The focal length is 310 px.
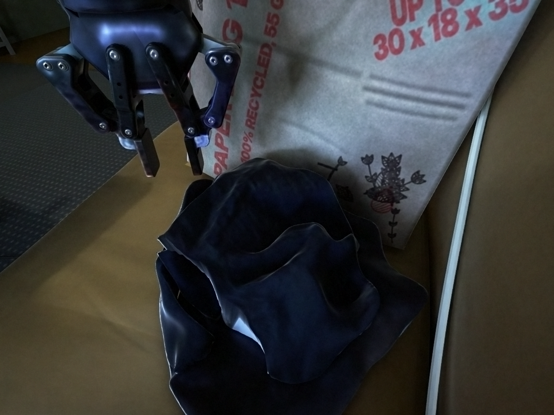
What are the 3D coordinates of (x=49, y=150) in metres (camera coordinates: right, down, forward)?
(-1.111, -0.279, 1.511)

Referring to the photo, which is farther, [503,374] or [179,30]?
[179,30]

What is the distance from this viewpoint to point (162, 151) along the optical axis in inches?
20.70

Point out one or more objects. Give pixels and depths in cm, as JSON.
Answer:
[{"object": "dark navy cloth", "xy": [306, 261], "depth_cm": 21.5}]

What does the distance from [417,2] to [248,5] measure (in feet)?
0.468

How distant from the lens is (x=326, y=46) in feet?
0.899

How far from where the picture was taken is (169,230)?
23.1 cm

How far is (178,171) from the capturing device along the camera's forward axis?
1.524 ft

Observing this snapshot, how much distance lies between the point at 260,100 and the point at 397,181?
0.160 meters

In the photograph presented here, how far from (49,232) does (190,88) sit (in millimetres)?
324

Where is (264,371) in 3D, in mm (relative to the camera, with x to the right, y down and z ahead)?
(-9, 122, 228)

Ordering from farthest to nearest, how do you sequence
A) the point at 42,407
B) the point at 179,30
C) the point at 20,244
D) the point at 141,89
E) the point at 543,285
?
the point at 20,244 > the point at 42,407 > the point at 141,89 > the point at 179,30 > the point at 543,285

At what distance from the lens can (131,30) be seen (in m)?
0.193

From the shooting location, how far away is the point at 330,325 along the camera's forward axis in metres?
0.213

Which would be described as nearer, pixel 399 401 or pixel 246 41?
pixel 399 401

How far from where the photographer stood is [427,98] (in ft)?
0.844

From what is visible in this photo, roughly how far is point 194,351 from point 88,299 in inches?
6.13

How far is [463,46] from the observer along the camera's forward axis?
0.753ft
